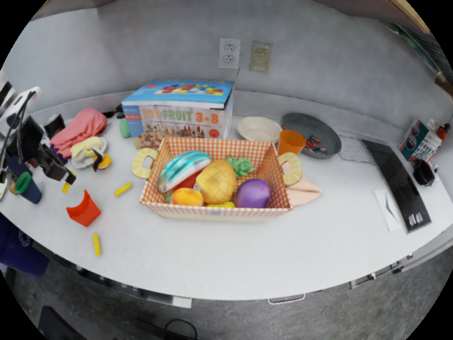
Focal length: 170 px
What's the grasp width for the striped plush toy located at (x=173, y=171)? Answer in m.
0.05 m
